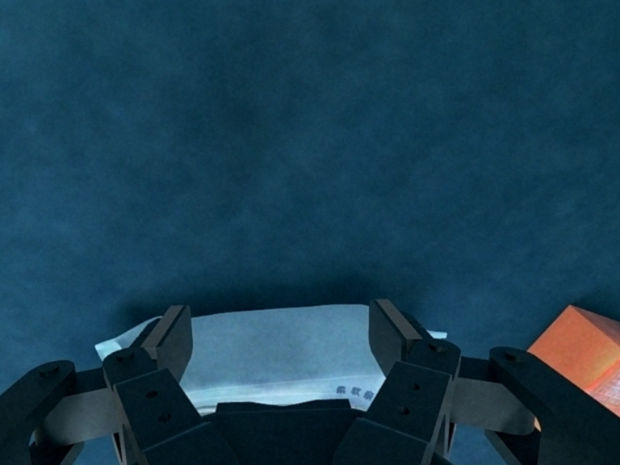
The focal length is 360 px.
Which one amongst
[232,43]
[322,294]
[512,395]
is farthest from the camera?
[322,294]

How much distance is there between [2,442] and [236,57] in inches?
6.37

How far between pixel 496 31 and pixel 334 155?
0.301ft

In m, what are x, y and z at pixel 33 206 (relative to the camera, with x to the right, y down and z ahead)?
(-0.153, -0.015, 0.185)

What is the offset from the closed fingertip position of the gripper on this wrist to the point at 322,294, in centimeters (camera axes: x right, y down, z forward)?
(2.0, 0.2, 8.4)

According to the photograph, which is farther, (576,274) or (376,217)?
(576,274)

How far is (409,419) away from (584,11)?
0.669 feet

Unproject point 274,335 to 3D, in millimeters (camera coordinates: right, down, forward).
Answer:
(-20, 56, 195)

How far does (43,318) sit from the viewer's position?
21.8 centimetres

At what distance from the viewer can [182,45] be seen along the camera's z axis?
0.16m

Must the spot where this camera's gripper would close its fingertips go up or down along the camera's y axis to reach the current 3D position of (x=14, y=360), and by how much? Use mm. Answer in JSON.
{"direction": "down", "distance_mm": 51}

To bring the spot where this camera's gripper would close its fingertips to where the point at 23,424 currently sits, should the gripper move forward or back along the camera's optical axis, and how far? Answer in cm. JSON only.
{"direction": "back", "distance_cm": 7.8}

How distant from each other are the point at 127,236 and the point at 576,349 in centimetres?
28.9

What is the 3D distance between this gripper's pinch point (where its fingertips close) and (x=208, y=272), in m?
0.09

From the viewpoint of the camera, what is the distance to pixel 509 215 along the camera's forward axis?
22.3 cm

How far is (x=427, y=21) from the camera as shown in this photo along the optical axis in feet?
0.56

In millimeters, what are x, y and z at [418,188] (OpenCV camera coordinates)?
(60, -25, 208)

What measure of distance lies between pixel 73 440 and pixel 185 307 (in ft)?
0.18

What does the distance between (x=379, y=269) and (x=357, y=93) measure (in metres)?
0.11

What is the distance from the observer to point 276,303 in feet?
0.77

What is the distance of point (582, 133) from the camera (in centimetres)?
20.5

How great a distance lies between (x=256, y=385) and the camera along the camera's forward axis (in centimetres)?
17.7

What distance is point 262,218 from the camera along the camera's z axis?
0.672 feet

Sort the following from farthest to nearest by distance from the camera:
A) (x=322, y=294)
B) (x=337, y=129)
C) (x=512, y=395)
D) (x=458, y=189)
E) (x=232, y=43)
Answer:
1. (x=322, y=294)
2. (x=458, y=189)
3. (x=337, y=129)
4. (x=232, y=43)
5. (x=512, y=395)

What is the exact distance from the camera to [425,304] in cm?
24.8

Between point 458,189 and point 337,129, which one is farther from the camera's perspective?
point 458,189

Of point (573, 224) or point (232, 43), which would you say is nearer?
point (232, 43)
